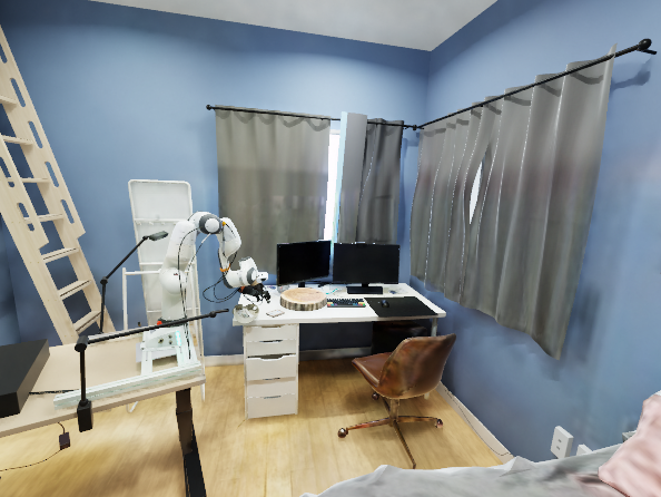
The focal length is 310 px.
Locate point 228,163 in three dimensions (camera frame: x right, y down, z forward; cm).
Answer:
(-79.0, -66.2, 244.4)

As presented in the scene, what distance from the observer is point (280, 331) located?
2061 millimetres

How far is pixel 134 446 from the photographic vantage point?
1915 mm

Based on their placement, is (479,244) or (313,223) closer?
(479,244)

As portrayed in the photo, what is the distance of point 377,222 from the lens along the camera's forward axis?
8.879 ft

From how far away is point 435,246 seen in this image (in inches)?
94.17

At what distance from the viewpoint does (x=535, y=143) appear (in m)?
1.541

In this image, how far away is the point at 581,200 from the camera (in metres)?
1.326

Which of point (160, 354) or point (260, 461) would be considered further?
point (260, 461)

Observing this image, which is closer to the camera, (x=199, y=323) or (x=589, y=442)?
(x=589, y=442)

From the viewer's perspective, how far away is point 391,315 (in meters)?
2.136

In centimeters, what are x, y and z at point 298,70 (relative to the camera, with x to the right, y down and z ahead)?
(-24.7, -140.3, 247.6)

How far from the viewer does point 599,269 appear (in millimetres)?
1325

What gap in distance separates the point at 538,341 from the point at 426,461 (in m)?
0.996

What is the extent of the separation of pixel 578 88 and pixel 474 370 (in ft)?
5.651

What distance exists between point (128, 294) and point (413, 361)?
2.309m

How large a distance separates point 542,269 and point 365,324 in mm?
1763
